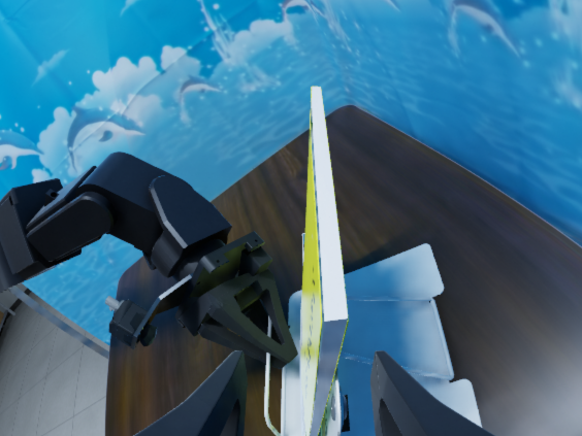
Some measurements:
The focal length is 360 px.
1. I want to know how far the yellow book @ [327, 309] is from the camera. (in inches) Roughly is fine.
4 in.
2. Say the depth of the point at [257, 334]. (in inches) Roughly is fine.
11 in.
3. Give me the range from the camera to the point at [459, 265]. (in inches) Roughly is fine.
12 in.
4. The point at [567, 342] vs the point at [446, 283]: is the first one nearer the camera?
Yes.
